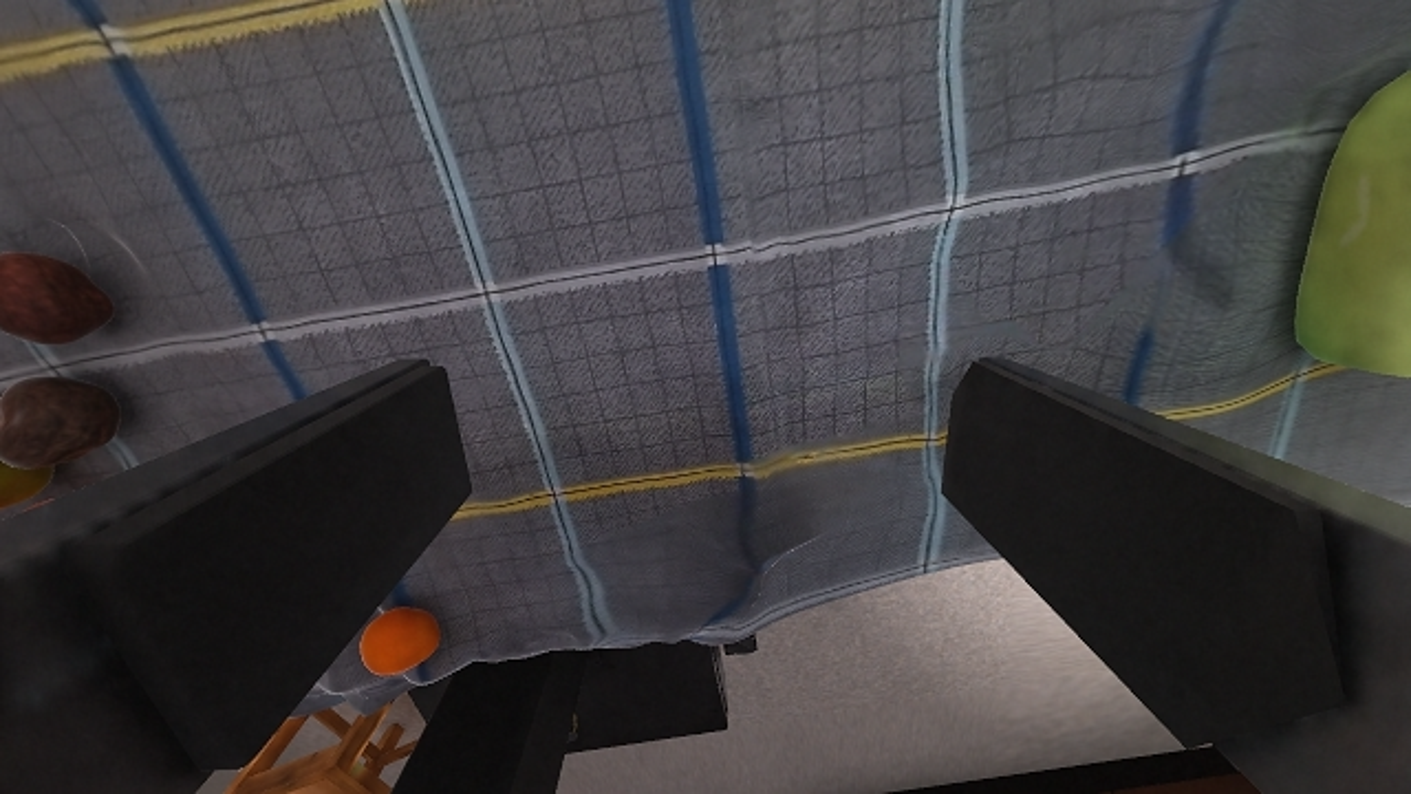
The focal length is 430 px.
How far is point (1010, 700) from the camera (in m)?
1.254
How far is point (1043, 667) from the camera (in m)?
1.208
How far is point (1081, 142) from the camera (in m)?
0.182
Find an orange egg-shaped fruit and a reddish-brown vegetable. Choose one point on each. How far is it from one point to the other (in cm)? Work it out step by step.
Orange egg-shaped fruit: at (415, 634), depth ≈ 23.8 cm
Reddish-brown vegetable: at (31, 296), depth ≈ 16.5 cm
Difference in the image plane ≈ 19.6 cm
Depth difference = 23.8 - 16.5 = 7.3 cm
Straight-line distance = sqrt(difference in the image plane^2 + depth difference^2) = sqrt(19.6^2 + 7.3^2) = 20.9 cm
